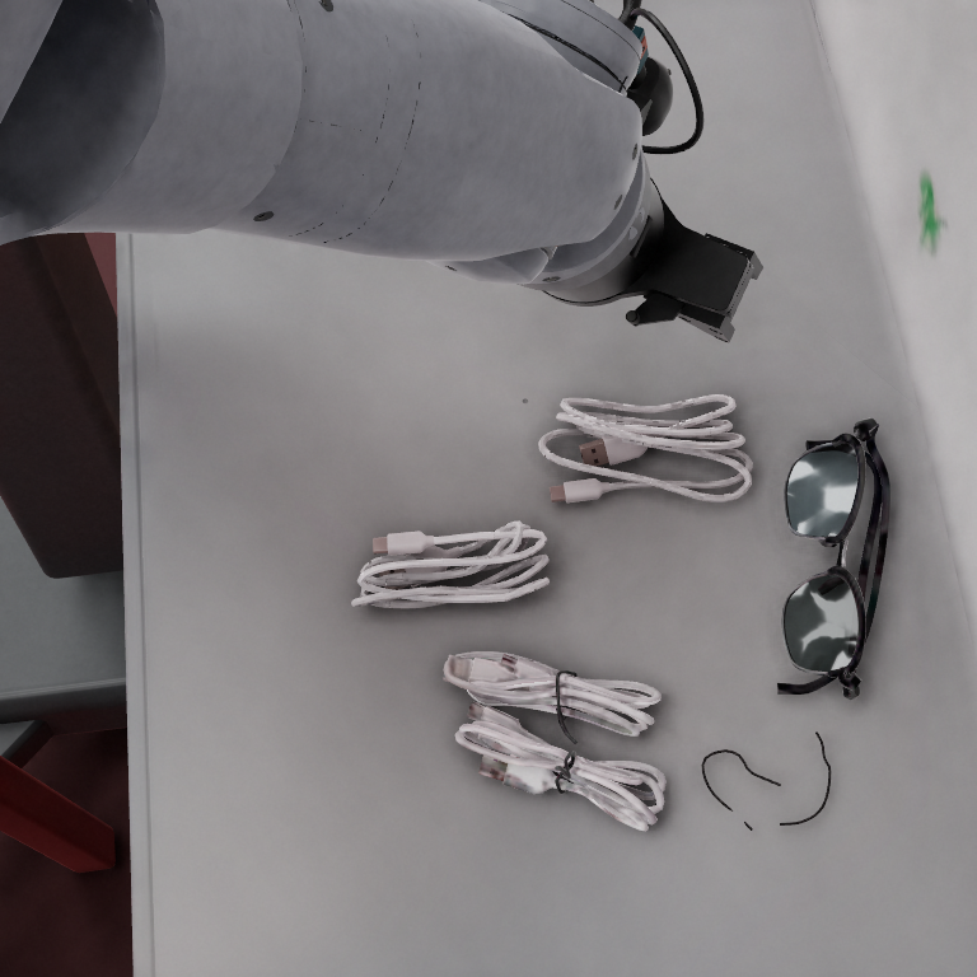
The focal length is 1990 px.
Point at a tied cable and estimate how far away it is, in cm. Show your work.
Pixel: (532, 753)
Edges: (458, 731), (662, 806)
Size in the image = sqrt((662 - 458)**2 + (806 - 731)**2) = 217 px
Actual size ~ 9.8 cm
Distance from the camera = focal length * actual size / size in the image = 1990 * 9.8 / 217 = 89.9 cm
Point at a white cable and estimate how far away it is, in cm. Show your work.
Pixel: (629, 439)
Edges: (539, 448), (731, 448)
Size in the image = 731 - 539 = 192 px
Actual size ~ 9.3 cm
Distance from the camera = focal length * actual size / size in the image = 1990 * 9.3 / 192 = 96.4 cm
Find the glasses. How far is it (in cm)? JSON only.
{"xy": [835, 480], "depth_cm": 94.1}
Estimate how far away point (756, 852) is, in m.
0.885
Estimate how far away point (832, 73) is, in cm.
108.1
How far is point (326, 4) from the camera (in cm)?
53.2
